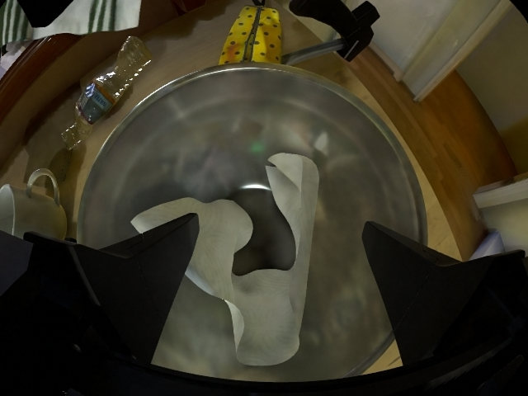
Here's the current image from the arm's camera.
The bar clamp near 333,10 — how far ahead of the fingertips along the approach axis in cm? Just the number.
13.7

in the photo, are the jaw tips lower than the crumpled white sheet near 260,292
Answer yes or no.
No.

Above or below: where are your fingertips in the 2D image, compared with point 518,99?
Below.

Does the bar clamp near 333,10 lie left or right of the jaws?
right

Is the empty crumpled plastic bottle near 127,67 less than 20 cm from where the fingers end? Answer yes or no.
No.

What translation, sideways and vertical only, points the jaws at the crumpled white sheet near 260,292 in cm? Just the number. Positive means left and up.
1.4, -8.8

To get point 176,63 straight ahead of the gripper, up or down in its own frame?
up

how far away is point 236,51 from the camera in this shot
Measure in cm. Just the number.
20.6

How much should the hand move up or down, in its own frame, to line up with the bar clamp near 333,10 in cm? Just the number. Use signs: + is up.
17.4

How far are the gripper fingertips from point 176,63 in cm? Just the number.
28.7

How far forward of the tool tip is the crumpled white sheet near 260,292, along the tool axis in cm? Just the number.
4.0

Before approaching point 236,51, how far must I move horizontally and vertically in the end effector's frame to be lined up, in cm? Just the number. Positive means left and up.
4.4, 12.4

